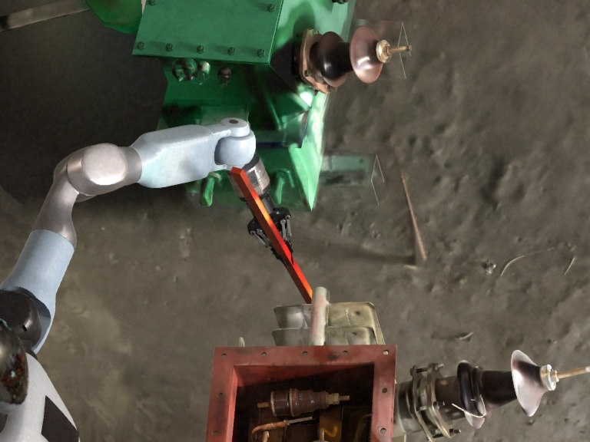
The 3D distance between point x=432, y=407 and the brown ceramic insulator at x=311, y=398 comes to 0.25 m.
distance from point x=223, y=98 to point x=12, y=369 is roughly 1.17 m
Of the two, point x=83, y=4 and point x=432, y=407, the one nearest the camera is point x=432, y=407.
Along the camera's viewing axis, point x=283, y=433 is 4.34 m out.
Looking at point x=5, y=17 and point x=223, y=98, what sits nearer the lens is point x=223, y=98.
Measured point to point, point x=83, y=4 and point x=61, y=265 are 1.67 m apart.
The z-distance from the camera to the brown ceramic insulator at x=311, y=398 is 4.32 m.
